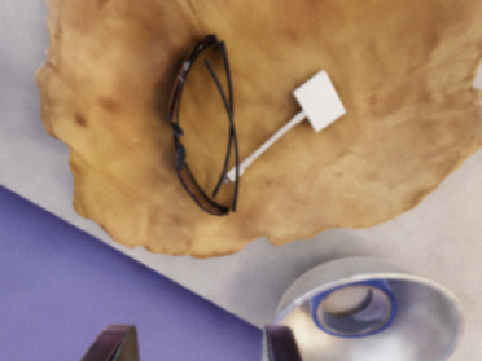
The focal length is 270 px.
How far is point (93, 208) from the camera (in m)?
0.23
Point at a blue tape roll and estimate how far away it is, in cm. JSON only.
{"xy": [384, 304], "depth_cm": 31.4}
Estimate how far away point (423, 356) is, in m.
0.31
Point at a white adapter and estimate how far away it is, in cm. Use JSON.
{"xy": [327, 100], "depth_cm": 21.2}
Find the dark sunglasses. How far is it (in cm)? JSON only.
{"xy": [189, 184], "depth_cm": 22.8}
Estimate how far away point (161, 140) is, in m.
0.23
